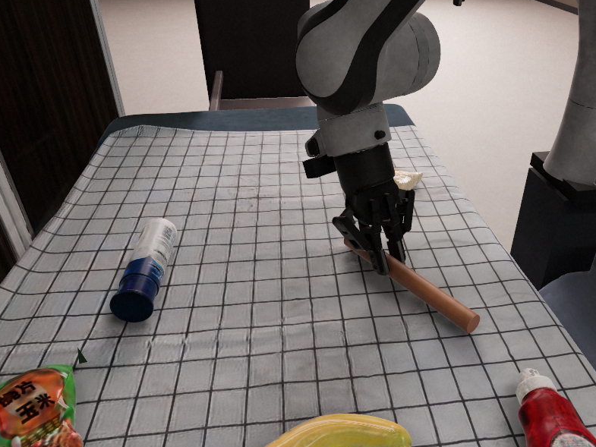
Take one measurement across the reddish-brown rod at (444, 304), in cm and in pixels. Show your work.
True span ≈ 14.5 cm
Edge pixels: (388, 266), (476, 326)
Span in the image = √((476 − 388)² + (326 − 266)²) = 107 px
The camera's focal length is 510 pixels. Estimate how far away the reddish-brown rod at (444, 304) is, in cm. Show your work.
Distance from the camera = focal length × true span / span in the image = 510 × 14.5 / 107 = 69.1 cm
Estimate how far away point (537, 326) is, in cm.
63.7
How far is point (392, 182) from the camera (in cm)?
69.0
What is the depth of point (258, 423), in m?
0.514
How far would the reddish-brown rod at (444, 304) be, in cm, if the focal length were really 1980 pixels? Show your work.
Distance from the camera = focal length × true span / span in the image = 1980 × 14.5 / 107 = 268.3 cm
